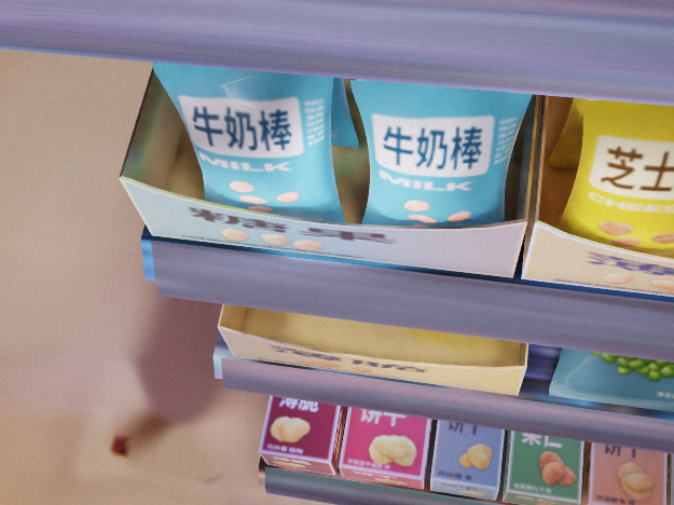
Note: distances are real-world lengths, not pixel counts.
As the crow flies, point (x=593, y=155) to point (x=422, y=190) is 0.109 meters.
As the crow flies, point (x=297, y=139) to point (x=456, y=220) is 0.126 meters.
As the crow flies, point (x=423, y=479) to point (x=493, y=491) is 0.089 meters.
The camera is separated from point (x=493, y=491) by 1.176 meters.
